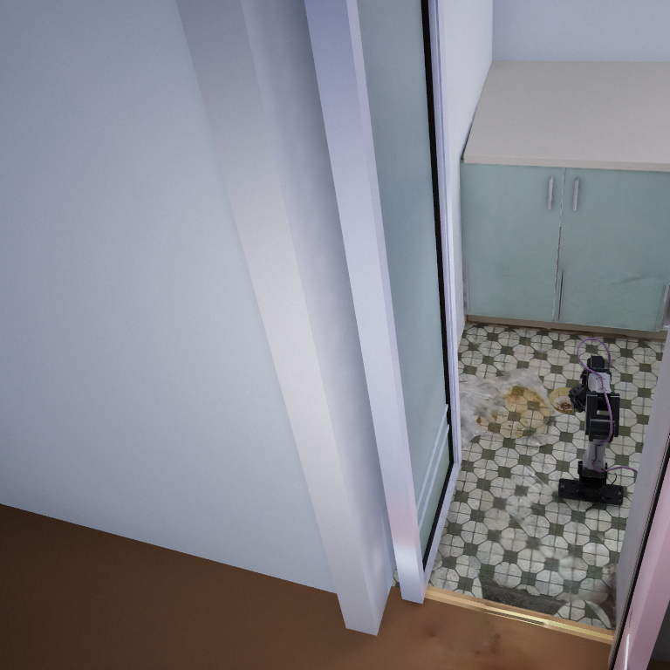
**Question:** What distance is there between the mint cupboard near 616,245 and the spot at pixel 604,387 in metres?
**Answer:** About 0.62 metres.

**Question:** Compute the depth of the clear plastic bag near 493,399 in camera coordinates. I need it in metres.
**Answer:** About 2.99 metres.

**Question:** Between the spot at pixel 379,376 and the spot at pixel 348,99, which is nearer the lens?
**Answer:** The spot at pixel 348,99.

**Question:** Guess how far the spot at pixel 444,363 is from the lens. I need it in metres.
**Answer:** About 2.37 metres.

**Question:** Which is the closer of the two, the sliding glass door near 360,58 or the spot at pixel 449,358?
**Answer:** The sliding glass door near 360,58.

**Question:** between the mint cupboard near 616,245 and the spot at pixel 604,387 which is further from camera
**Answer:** The mint cupboard near 616,245.

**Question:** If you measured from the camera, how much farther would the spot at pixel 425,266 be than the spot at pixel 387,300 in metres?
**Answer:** About 0.38 metres.

